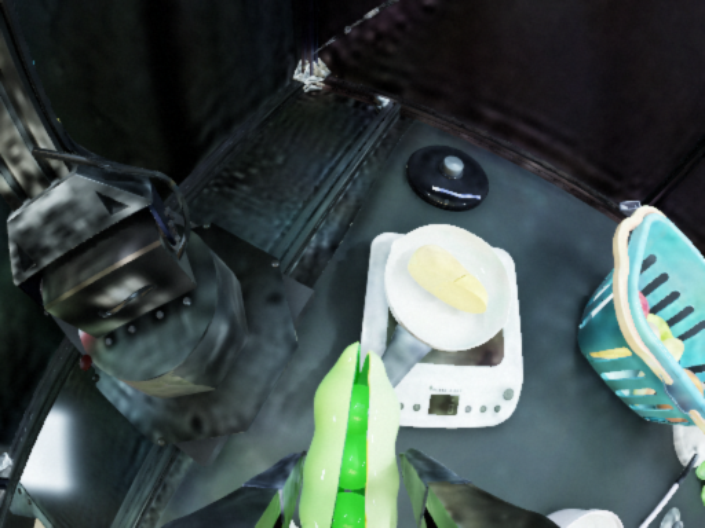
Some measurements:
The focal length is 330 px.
Question: what depth is the yellow food seen at 428,266 at
In millimeters, please.
Answer: 266 mm from the camera.

Question: the green vegetable seen at 344,435 or point 500,266 nearer to camera
Answer: The green vegetable seen at 344,435 is closer.

Question: What depth would a depth sensor at the camera report for the black round lid seen at 450,187? In millimeters, please.
Answer: Approximately 387 mm.

